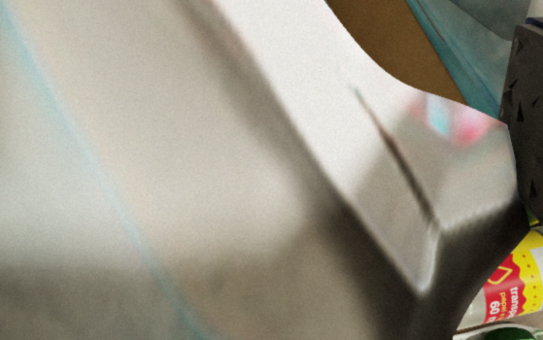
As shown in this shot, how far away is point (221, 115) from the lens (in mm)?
63

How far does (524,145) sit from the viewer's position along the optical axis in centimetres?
8.0

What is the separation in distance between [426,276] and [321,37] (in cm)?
3.9

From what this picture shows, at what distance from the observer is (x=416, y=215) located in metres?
0.078

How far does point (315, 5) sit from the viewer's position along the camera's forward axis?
80 millimetres

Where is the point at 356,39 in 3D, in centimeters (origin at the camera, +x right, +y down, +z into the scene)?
(3.2, -4.9, 19.4)

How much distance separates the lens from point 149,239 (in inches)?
2.18

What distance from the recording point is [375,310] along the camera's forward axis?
6.9 cm

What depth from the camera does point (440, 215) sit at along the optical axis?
8.0 centimetres

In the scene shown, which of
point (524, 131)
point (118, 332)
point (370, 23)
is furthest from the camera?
point (370, 23)

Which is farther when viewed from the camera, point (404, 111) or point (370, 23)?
point (370, 23)

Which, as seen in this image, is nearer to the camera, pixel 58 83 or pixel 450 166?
pixel 58 83

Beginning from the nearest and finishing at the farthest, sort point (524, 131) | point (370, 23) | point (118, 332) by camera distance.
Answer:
1. point (118, 332)
2. point (524, 131)
3. point (370, 23)

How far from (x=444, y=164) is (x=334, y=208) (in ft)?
0.074

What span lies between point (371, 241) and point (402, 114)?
22mm

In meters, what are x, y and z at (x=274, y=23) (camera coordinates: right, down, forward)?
(0.000, -0.021, 0.073)

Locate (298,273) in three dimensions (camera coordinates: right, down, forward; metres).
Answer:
(0.003, 0.013, 0.064)

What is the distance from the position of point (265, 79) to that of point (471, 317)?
197mm

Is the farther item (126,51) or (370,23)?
(370,23)

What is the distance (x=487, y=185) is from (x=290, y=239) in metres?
0.036

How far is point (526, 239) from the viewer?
0.237m

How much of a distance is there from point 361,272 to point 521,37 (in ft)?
0.147

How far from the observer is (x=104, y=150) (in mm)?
56
